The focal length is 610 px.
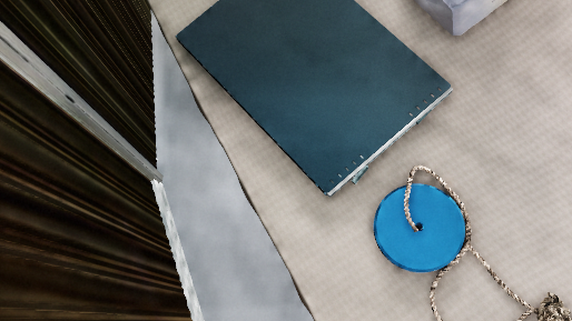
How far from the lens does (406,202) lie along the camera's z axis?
726 millimetres

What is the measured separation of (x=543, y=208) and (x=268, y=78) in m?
0.368

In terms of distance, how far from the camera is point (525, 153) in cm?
75.3

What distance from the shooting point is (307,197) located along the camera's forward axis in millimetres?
755

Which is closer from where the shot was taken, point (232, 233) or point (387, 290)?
point (387, 290)

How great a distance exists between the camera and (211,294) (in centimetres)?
139.2

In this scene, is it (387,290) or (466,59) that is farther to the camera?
(466,59)

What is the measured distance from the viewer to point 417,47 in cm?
79.9

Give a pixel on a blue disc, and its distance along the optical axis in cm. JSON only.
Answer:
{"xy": [388, 230], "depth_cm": 72.4}

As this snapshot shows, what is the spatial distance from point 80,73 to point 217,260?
0.584 meters

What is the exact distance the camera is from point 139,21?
56.60 inches

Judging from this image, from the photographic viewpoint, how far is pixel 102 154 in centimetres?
106.2

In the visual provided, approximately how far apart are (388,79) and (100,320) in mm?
474

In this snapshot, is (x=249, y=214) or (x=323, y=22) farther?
(x=249, y=214)

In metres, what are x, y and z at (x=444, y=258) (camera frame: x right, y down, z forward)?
(0.182, 0.113, 0.712)

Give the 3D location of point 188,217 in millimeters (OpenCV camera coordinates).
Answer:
(-232, 135, 1444)

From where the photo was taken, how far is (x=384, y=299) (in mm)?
717

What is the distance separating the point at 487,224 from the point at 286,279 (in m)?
0.727

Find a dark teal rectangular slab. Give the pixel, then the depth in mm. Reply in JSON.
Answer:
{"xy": [344, 76], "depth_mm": 779}
